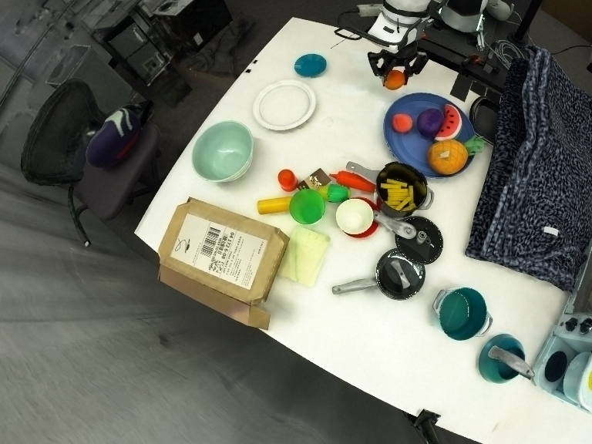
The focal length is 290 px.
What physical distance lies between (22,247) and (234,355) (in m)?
0.850

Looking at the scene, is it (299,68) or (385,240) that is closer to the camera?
(385,240)

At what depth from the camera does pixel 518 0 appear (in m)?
0.767

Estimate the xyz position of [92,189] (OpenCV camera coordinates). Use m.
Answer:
(-0.951, -0.153, 1.097)

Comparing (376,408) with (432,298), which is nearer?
(432,298)

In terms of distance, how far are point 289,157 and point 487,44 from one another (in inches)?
33.66

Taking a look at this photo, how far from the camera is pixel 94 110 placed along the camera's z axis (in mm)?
1047

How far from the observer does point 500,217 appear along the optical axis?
1.631 feet

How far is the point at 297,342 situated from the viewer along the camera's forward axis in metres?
0.621

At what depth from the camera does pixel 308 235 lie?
667mm

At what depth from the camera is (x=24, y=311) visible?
1.410 ft

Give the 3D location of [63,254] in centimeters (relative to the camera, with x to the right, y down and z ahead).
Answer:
(-91.9, 13.0, 86.8)

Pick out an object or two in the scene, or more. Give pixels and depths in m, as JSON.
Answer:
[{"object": "teal kettle", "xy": [493, 364], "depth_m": 0.472}, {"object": "dark blue blanket", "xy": [530, 139], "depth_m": 0.440}, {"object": "green plastic cup", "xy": [311, 212], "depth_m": 0.680}, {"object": "brown cardboard box", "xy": [244, 258], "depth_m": 0.567}, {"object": "plush watermelon slice", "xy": [455, 122], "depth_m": 0.607}, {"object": "black pot lid", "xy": [418, 236], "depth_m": 0.583}]

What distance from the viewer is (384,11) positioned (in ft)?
1.335

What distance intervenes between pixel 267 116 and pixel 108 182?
2.724ft

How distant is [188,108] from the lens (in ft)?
5.893

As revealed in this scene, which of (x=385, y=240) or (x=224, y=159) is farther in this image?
(x=224, y=159)

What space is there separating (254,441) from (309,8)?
258.4 centimetres
